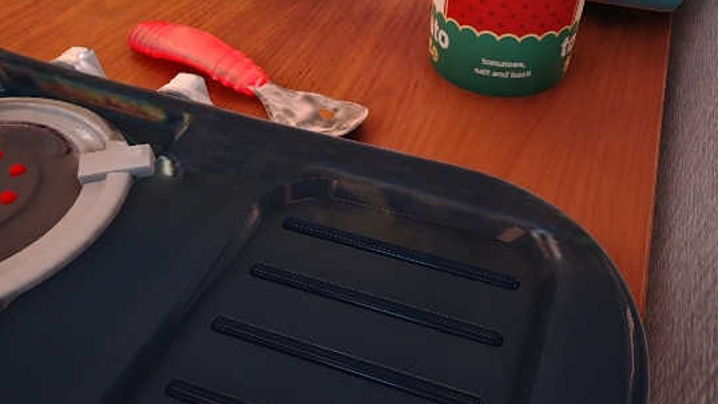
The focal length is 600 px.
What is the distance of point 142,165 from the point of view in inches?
6.25

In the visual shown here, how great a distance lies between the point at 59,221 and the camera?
15.0 cm

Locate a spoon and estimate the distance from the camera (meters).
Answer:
(254, 80), 0.256 meters

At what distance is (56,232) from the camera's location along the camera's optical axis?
14.6 cm

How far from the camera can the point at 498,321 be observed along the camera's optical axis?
13.1 centimetres

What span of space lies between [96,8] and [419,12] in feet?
0.563

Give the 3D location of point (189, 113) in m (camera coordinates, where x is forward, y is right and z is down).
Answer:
(0.181, -0.050, -0.026)

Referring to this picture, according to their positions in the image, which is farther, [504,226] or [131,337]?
[504,226]

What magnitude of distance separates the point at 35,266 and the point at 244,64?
0.146 m

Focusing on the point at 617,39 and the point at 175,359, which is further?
the point at 617,39

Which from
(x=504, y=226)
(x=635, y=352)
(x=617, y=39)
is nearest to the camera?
(x=635, y=352)

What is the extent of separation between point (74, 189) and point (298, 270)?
0.209 feet

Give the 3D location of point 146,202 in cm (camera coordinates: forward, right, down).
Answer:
(15.4, -5.3, 0.0)

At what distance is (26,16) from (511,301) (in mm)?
302

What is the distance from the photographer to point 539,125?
0.248m

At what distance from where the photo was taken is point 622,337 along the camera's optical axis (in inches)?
4.83

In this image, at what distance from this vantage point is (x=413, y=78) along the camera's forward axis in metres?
0.274

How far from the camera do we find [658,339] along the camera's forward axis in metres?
0.188
